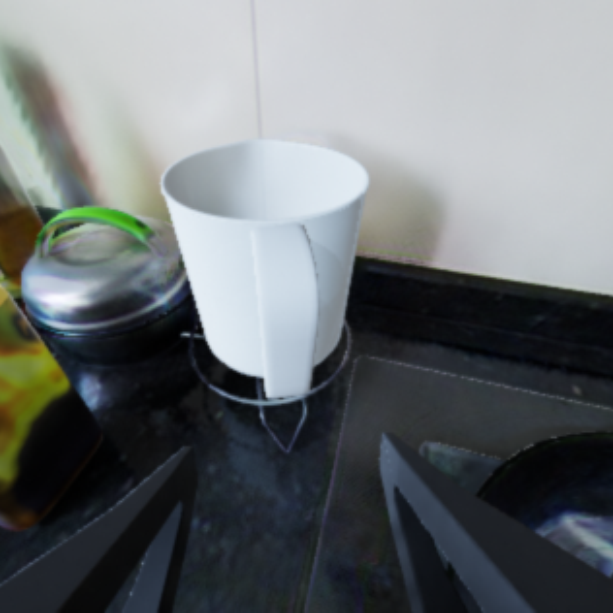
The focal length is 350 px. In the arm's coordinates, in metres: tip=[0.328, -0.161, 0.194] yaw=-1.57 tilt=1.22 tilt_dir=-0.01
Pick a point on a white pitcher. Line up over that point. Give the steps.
White pitcher: pixel (276, 293)
Where the gripper would land: (290, 567)
Offset right in the image ≈ -0.005 m
Offset up in the image ≈ 0.061 m
Image right, in the arm's axes = (cos(yaw), sin(yaw)) = (cos(-1.57), sin(-1.57)) = (0.001, -1.000)
Image up, in the arm's axes = (-sin(yaw), cos(yaw)) = (1.000, 0.001)
Move = offset right × image right + offset up × image up = -0.005 × (0.001, -1.000) + 0.061 × (1.000, 0.001) = (0.061, 0.005) m
Target = tip + move = (0.328, -0.161) + (0.061, 0.005) = (0.389, -0.156) m
Length of the move = √(0.061² + 0.005²) = 0.061 m
Lined up already (within 0.02 m)? 0.061 ≥ 0.02, so no
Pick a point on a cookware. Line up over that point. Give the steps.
Cookware: pixel (92, 290)
Where the gripper would land: (290, 567)
Offset right in the image ≈ -0.146 m
Offset up in the image ≈ 0.156 m
Image right, in the arm's axes = (cos(yaw), sin(yaw)) = (cos(-1.57), sin(-1.57)) = (0.001, -1.000)
Image up, in the arm's axes = (-sin(yaw), cos(yaw)) = (1.000, 0.001)
Move = offset right × image right + offset up × image up = -0.146 × (0.001, -1.000) + 0.156 × (1.000, 0.001) = (0.156, 0.146) m
Target = tip + move = (0.328, -0.161) + (0.156, 0.146) = (0.484, -0.015) m
Length of the move = √(0.156² + 0.146²) = 0.214 m
Lined up already (within 0.02 m)? 0.214 ≥ 0.02, so no
